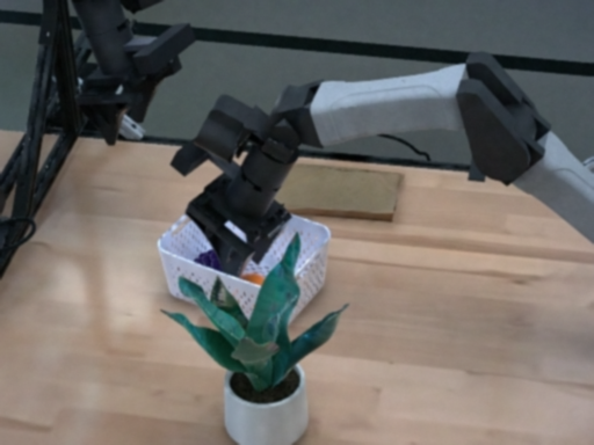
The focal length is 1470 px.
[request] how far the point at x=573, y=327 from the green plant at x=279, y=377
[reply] 1.4 feet
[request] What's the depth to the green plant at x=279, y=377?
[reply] 5.6 feet
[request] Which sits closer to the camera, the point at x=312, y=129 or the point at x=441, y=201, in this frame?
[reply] the point at x=312, y=129
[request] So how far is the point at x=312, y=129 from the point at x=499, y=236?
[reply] 1.4 feet
